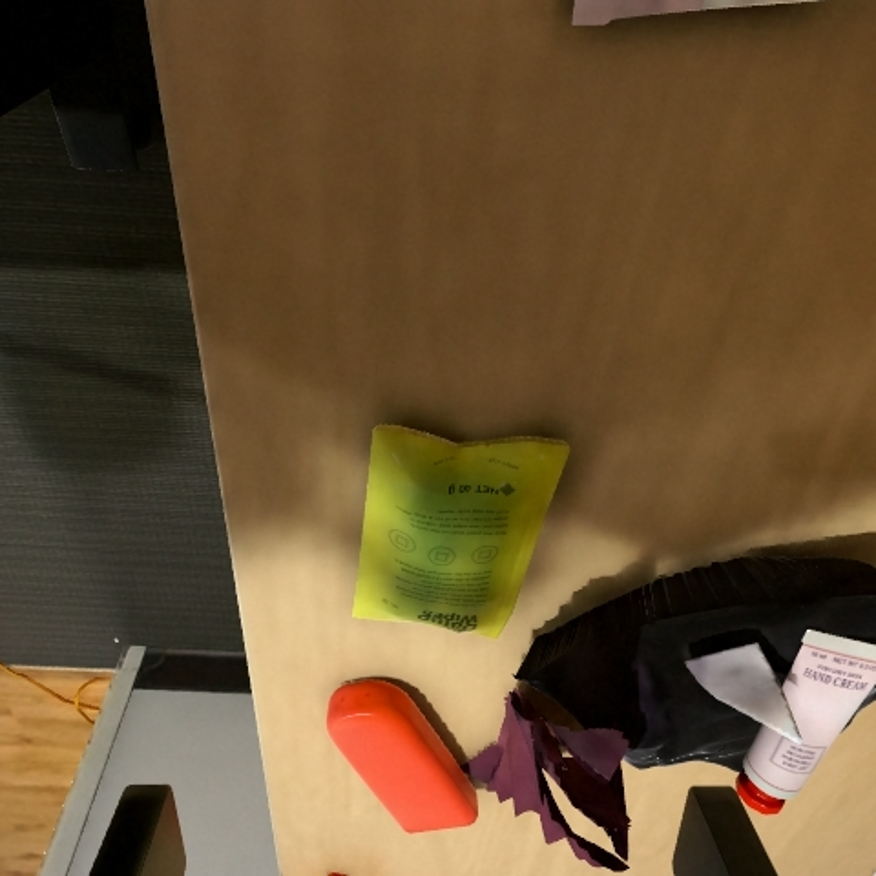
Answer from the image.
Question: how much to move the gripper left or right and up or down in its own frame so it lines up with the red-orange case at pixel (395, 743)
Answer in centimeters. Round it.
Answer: Move 1cm left and 14cm down.

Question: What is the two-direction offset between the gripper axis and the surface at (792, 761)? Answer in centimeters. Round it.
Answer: Move the gripper 13cm right and 9cm down.

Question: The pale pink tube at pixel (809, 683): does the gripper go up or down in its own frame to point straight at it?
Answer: Go down.

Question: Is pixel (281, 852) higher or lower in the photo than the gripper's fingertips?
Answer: In the photo, pixel (281, 852) appears lower than the gripper's fingertips.

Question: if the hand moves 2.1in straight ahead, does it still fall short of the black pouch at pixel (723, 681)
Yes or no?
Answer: yes

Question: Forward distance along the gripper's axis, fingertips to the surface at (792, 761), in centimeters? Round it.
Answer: 8cm or so.

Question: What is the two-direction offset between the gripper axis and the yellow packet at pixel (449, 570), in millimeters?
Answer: It's 12mm right and 27mm down.

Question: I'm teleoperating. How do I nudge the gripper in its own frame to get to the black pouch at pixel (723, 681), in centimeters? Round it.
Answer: Shift 10cm right, 6cm down and 8cm forward.

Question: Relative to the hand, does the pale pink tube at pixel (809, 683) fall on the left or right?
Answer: Should be right.

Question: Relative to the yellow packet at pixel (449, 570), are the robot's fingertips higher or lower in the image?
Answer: The robot's fingertips are lower in the image.

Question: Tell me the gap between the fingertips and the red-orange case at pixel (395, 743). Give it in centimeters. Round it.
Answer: approx 19cm

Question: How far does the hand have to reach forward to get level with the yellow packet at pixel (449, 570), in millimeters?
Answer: 101mm.

